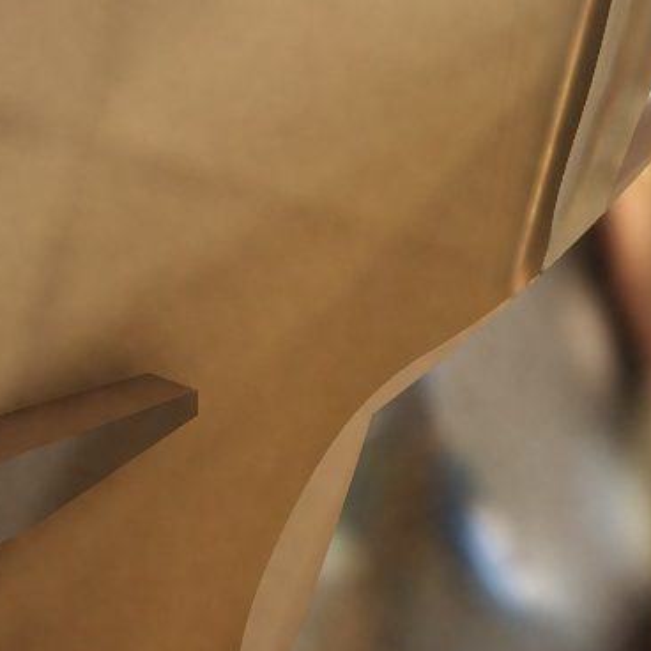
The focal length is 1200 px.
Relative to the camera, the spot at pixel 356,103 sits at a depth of 5.0 inches.
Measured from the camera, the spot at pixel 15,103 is 3.6 inches away.
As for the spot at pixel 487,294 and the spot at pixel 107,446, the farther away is the spot at pixel 487,294.
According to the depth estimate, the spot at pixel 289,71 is 4.6 inches from the camera.
